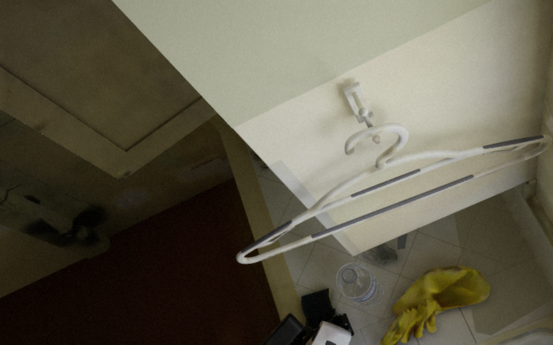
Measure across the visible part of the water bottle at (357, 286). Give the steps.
True span ≈ 6.9 cm
Edges: (347, 297), (371, 273)
Apparent span = √((371 − 347)² + (297 − 273)²) = 34 px
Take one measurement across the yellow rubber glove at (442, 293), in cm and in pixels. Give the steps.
True span ≈ 21.2 cm
Edges: (391, 325), (478, 271)
Apparent span = √((478 − 391)² + (325 − 271)²) = 102 px
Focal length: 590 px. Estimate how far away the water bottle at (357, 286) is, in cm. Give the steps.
Depth = focal length × true span / apparent span = 590 × 6.9 / 34 = 119.7 cm
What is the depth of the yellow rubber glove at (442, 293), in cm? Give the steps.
Depth = focal length × true span / apparent span = 590 × 21.2 / 102 = 122.6 cm
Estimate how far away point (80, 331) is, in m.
2.636
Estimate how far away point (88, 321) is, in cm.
264.0
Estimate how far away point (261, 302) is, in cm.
239.5
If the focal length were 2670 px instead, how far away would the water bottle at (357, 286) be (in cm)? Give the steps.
Depth = focal length × true span / apparent span = 2670 × 6.9 / 34 = 541.9 cm
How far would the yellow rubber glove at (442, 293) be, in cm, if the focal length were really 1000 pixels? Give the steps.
Depth = focal length × true span / apparent span = 1000 × 21.2 / 102 = 207.8 cm
